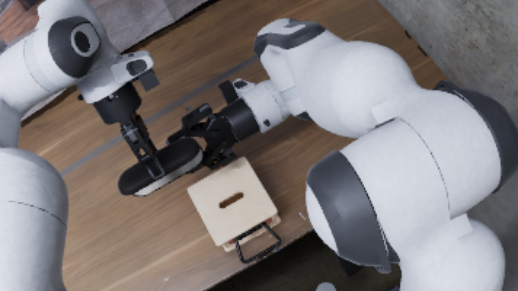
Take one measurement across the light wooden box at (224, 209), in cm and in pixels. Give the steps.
Actual size: about 15.0 cm
Edge pixels: (203, 222), (264, 187)
Size in pixels = sqrt((264 - 203)^2 + (222 - 187)^2) = 70 px
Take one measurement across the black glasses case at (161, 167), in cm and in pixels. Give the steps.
Actual size: about 16.1 cm
Edge pixels: (120, 192), (200, 145)
Size in pixels = sqrt((200 - 120)^2 + (192 - 145)^2) = 93 px
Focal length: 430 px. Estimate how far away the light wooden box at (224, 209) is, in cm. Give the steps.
Depth = focal length * actual size / size in pixels = 430 * 15.0 / 70 = 92.1 cm
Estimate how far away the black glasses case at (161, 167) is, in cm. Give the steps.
Depth = focal length * actual size / size in pixels = 430 * 16.1 / 93 = 74.4 cm
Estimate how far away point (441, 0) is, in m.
0.915
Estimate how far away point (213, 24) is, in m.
1.238
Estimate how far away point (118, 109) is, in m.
0.659
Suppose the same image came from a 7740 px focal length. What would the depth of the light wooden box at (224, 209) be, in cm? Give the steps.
Depth = focal length * actual size / size in pixels = 7740 * 15.0 / 70 = 1658.6 cm
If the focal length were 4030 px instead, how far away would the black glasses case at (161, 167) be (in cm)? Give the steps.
Depth = focal length * actual size / size in pixels = 4030 * 16.1 / 93 = 697.7 cm
